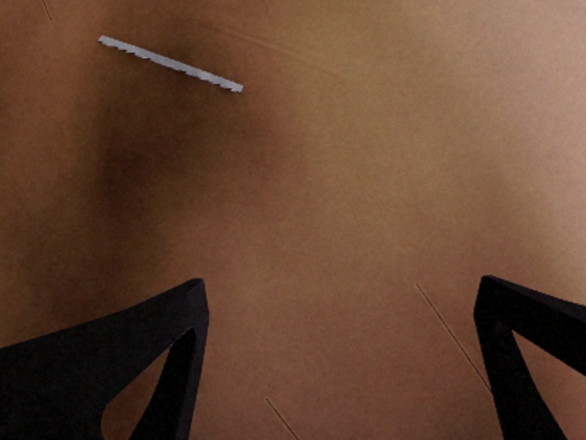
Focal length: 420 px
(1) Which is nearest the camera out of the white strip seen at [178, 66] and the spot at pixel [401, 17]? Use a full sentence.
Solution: Comparing the white strip seen at [178, 66] with the spot at pixel [401, 17], the nearer to the camera is the white strip seen at [178, 66].
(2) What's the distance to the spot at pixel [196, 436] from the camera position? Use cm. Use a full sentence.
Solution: The spot at pixel [196, 436] lies at roughly 22.0 cm from the camera.
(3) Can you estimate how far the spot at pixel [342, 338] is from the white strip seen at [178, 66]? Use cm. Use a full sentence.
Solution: Measured point to point, the white strip seen at [178, 66] and the spot at pixel [342, 338] are 21.8 cm apart.
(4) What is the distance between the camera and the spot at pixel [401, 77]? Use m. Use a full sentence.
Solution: The estimated depth of the spot at pixel [401, 77] from the camera is 0.324 m.
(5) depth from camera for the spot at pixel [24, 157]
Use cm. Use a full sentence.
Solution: The distance between the lens and the spot at pixel [24, 157] is 24.5 cm.
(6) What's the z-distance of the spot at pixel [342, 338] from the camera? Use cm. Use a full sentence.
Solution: Seen from the camera, the spot at pixel [342, 338] lies at a depth of 25.4 cm.
